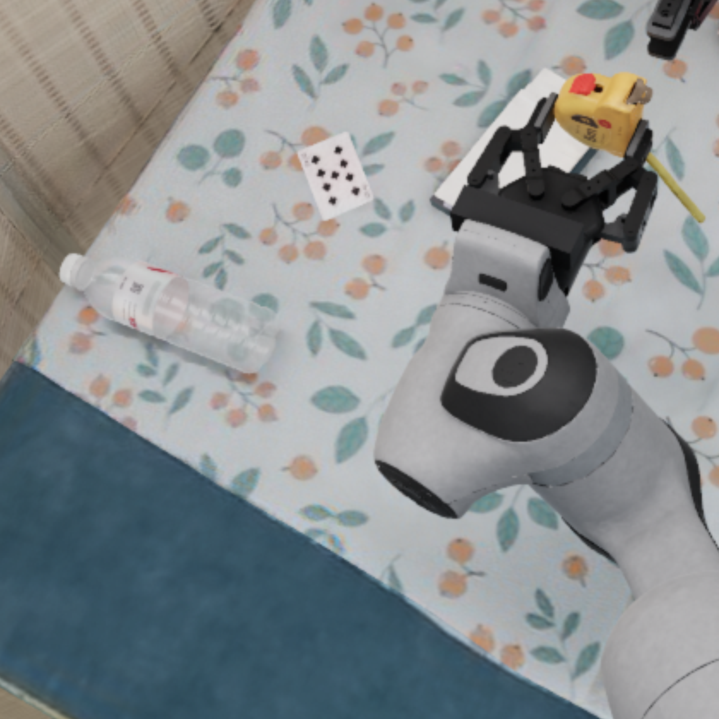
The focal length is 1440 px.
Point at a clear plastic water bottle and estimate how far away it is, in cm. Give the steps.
Position in the image: (190, 315)
Edge pixels: (71, 267), (274, 347)
Apparent span = √((274 - 71)² + (347 - 267)²) = 218 px
Physical span ≈ 21.5 cm
Distance = focal length × physical span / apparent span = 1440 × 21.5 / 218 = 142.0 cm
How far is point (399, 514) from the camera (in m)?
1.269
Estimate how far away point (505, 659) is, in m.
1.196
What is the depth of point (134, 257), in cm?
144.2
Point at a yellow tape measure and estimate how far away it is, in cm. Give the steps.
Position in the image: (608, 120)
Edge pixels: (561, 87), (638, 122)
Apparent span = √((638 - 561)² + (122 - 87)²) = 85 px
Physical span ≈ 6.5 cm
Distance = focal length × physical span / apparent span = 1440 × 6.5 / 85 = 110.1 cm
